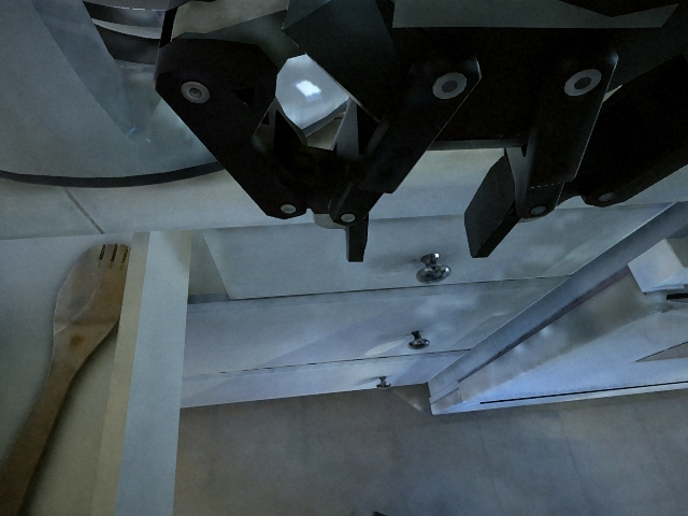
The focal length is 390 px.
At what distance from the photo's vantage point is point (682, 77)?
0.10 meters

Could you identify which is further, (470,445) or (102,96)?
(470,445)

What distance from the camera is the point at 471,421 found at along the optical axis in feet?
3.41

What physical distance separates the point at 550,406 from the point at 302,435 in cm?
67.4

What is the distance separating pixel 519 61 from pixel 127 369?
255mm

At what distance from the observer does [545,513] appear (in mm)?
956

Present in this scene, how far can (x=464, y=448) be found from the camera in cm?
100.7

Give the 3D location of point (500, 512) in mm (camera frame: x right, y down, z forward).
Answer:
(375, 610, 948)

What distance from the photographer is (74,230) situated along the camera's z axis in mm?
238

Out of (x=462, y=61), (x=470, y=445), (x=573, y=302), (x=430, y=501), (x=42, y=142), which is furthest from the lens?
(x=470, y=445)

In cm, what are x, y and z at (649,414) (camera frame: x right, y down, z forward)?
(83.5, 42.7, 109.0)

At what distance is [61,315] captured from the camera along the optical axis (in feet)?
1.10

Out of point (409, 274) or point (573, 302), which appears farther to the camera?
point (573, 302)

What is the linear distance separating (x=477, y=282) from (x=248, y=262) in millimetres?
252

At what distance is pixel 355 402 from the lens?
3.399ft

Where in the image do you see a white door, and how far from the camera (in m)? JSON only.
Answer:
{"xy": [631, 328], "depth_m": 0.424}

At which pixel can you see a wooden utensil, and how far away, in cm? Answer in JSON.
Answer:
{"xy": [88, 298], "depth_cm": 34.7}

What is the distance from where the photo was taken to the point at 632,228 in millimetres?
347

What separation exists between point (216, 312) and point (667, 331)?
50.7 cm
